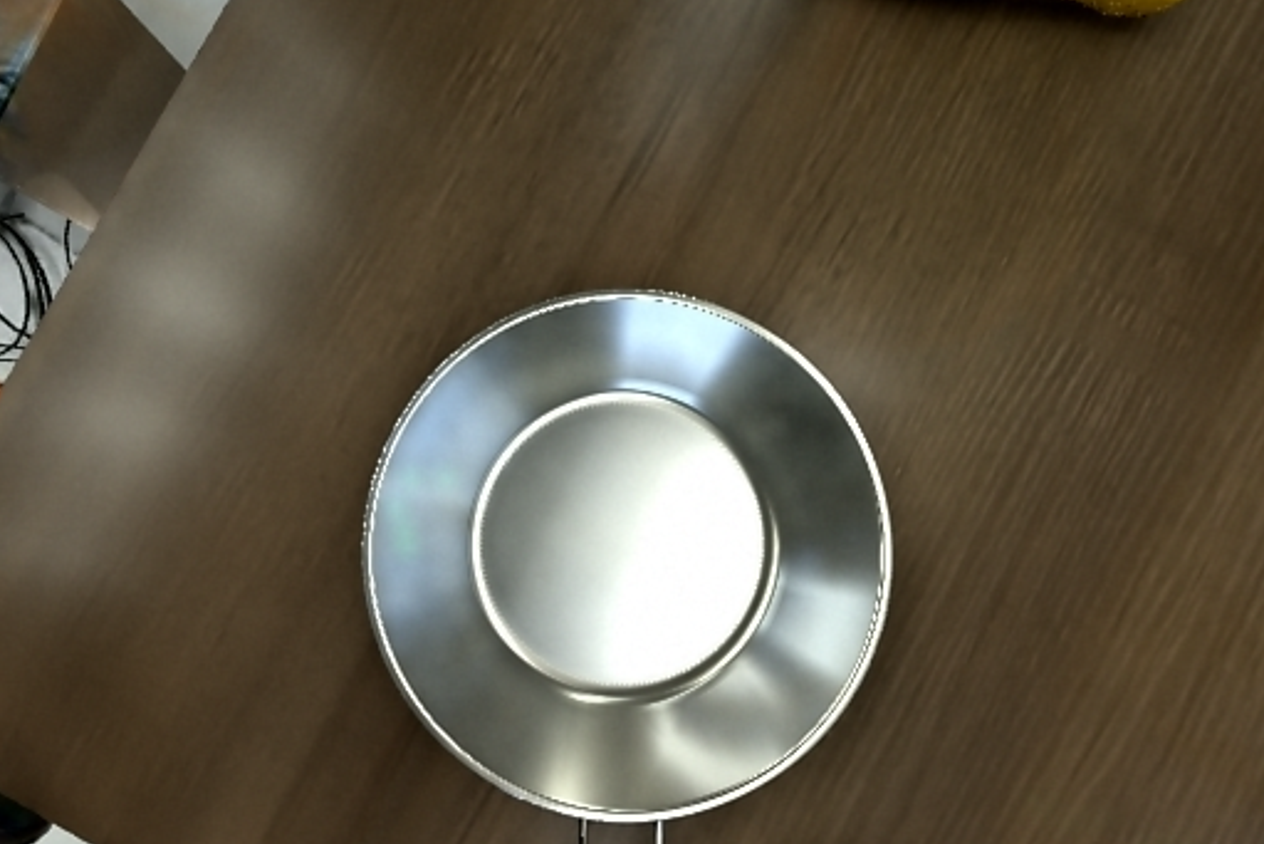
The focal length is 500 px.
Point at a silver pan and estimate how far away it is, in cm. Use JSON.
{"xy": [656, 454], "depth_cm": 15.2}
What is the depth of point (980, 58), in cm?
15.9
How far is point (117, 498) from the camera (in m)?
0.154
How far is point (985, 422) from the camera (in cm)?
15.4
